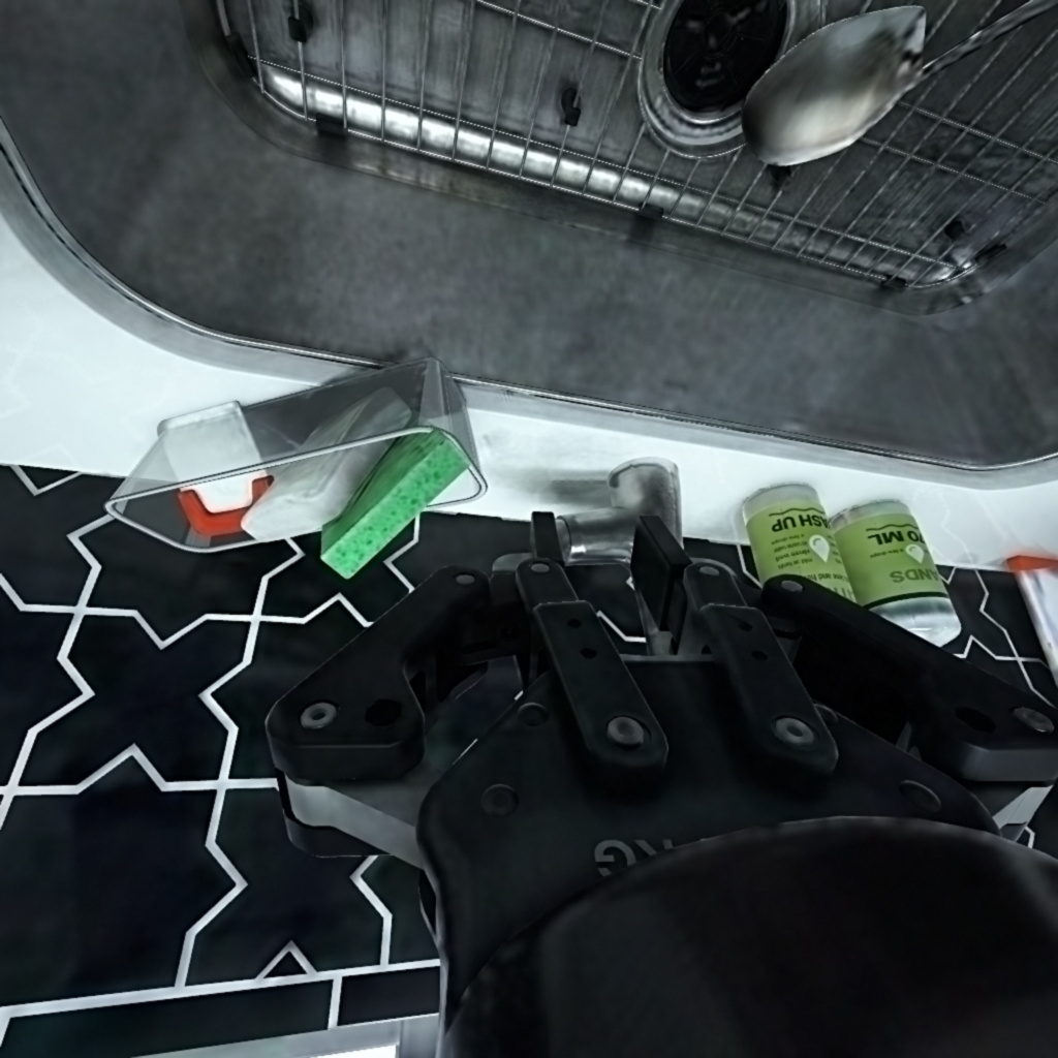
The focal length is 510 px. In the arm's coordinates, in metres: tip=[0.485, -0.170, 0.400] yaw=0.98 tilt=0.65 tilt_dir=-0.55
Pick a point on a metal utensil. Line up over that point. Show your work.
Metal utensil: at (830, 82)
Spot straight below the gripper: (543, 39)
Error right in the picture: about 0.201 m
Error up in the picture: about 0.000 m
Picture right, in the arm's axes = (cos(yaw), sin(yaw)) = (cos(0.98), sin(0.98)) = (0.557, 0.830)
Picture up, in the arm's axes = (-sin(yaw), cos(yaw)) = (-0.830, 0.557)
Move = error right * picture right + error up * picture up = 0.201 * (0.557, 0.830) + 0.000 * (-0.830, 0.557) = (0.112, 0.167) m
Goal = tip + move = (0.485, -0.170) + (0.112, 0.167) = (0.597, -0.003) m
Length of the move = sqrt(0.112^2 + 0.167^2) = 0.201 m
Lined up before the move (within 0.02 m)? 0.201 >= 0.02, so no
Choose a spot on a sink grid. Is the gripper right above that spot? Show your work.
Sink grid: at (569, 99)
Spot straight below the gripper: (543, 39)
Error right in the picture: about 0.021 m
Error up in the picture: about -0.027 m
Picture right, in the arm's axes = (cos(yaw), sin(yaw)) = (cos(0.98), sin(0.98)) = (0.557, 0.830)
Picture up, in the arm's axes = (-sin(yaw), cos(yaw)) = (-0.830, 0.557)
Move = error right * picture right + error up * picture up = 0.021 * (0.557, 0.830) + (-0.027) * (-0.830, 0.557) = (0.034, 0.002) m
Goal = tip + move = (0.485, -0.170) + (0.034, 0.002) = (0.519, -0.168) m
Length of the move = sqrt(0.034^2 + 0.002^2) = 0.034 m
Lined up (within 0.02 m)? 0.034 >= 0.02, so no
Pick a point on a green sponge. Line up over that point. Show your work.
Green sponge: at (403, 470)
Spot straight below the gripper: (543, 39)
Error right in the picture: about -0.074 m
Error up in the picture: about -0.042 m
Picture right, in the arm's axes = (cos(yaw), sin(yaw)) = (cos(0.98), sin(0.98)) = (0.557, 0.830)
Picture up, in the arm's axes = (-sin(yaw), cos(yaw)) = (-0.830, 0.557)
Move = error right * picture right + error up * picture up = -0.074 * (0.557, 0.830) + (-0.042) * (-0.830, 0.557) = (-0.006, -0.085) m
Goal = tip + move = (0.485, -0.170) + (-0.006, -0.085) = (0.479, -0.255) m
Length of the move = sqrt((-0.006)^2 + (-0.085)^2) = 0.085 m
Lined up before the move (within 0.02 m)? 0.085 >= 0.02, so no
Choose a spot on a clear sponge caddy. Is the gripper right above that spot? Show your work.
Clear sponge caddy: at (385, 398)
Spot straight below the gripper: (543, 39)
Error right in the picture: about -0.091 m
Error up in the picture: about -0.061 m
Picture right, in the arm's axes = (cos(yaw), sin(yaw)) = (cos(0.98), sin(0.98)) = (0.557, 0.830)
Picture up, in the arm's axes = (-sin(yaw), cos(yaw)) = (-0.830, 0.557)
Move = error right * picture right + error up * picture up = -0.091 * (0.557, 0.830) + (-0.061) * (-0.830, 0.557) = (0.000, -0.110) m
Goal = tip + move = (0.485, -0.170) + (0.000, -0.110) = (0.485, -0.280) m
Length of the move = sqrt(0.000^2 + (-0.110)^2) = 0.110 m
Lined up (within 0.02 m)? 0.110 >= 0.02, so no
